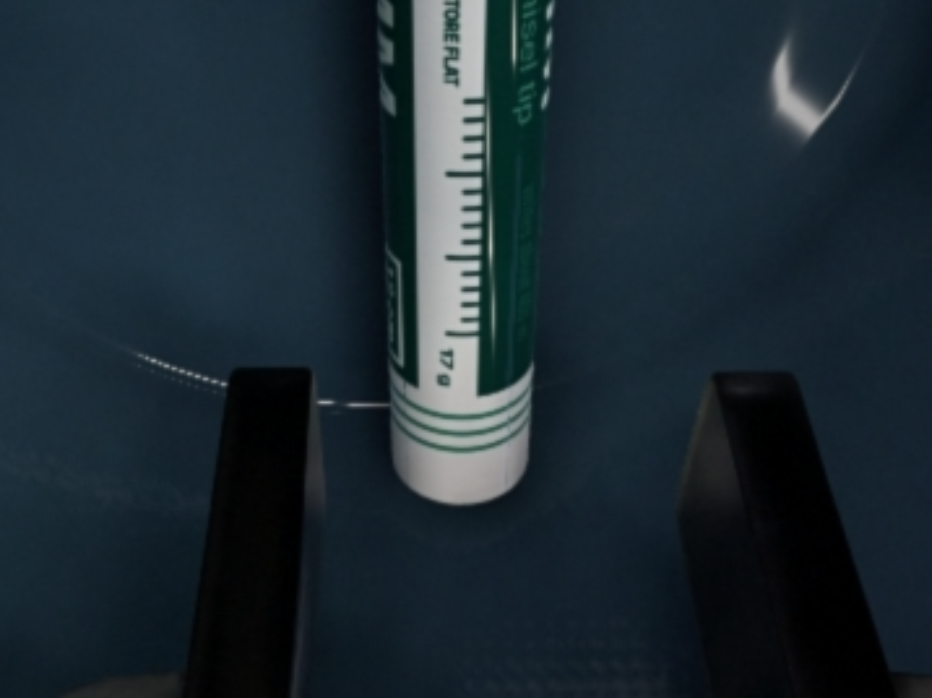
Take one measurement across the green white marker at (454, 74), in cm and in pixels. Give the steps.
Real size ≈ 1.7 cm
Edge pixels: (380, 74), (549, 74)
Size in the image = 549 - 380 = 169 px
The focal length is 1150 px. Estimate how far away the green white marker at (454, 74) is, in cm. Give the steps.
Depth = focal length · real size / size in the image = 1150 · 1.7 / 169 = 11.6 cm
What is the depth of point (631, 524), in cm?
14.3
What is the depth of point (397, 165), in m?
0.118
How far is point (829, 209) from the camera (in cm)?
14.1
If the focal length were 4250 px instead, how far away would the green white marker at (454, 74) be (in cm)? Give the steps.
Depth = focal length · real size / size in the image = 4250 · 1.7 / 169 = 42.8 cm
